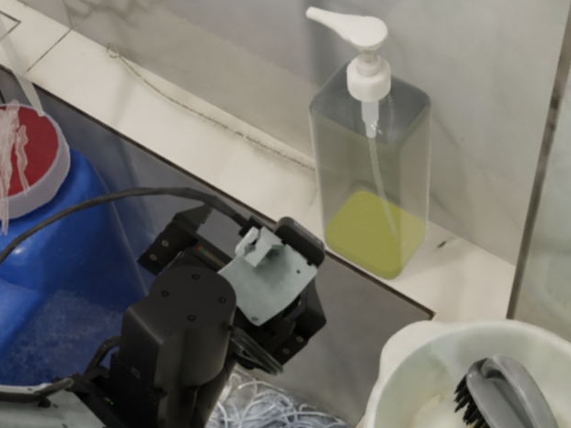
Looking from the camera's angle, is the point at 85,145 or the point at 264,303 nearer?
the point at 264,303

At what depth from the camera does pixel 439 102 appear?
891 millimetres

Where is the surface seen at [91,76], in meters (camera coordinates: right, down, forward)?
(-0.211, -0.150, 1.177)

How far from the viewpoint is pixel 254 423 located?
50.93 inches

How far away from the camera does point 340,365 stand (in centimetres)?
119.3

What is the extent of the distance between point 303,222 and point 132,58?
289 mm

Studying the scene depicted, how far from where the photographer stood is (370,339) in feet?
3.613

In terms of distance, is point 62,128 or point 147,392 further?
point 62,128

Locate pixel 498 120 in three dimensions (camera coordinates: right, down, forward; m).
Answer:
(0.174, -0.076, 0.859)

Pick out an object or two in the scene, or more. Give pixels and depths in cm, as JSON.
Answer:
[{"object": "grey scrub brush", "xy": [509, 413], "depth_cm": 84.8}, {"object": "soap pump bottle", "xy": [355, 157], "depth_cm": 86.0}]

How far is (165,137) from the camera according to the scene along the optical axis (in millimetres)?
1120

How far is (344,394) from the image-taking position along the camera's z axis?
1242 mm

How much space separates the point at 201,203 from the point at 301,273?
1.229ft

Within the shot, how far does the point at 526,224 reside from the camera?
80.1 centimetres

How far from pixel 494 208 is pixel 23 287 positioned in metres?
0.471

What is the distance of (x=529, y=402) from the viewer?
0.810 m

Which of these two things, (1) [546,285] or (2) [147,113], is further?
(2) [147,113]

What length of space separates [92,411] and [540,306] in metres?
0.382
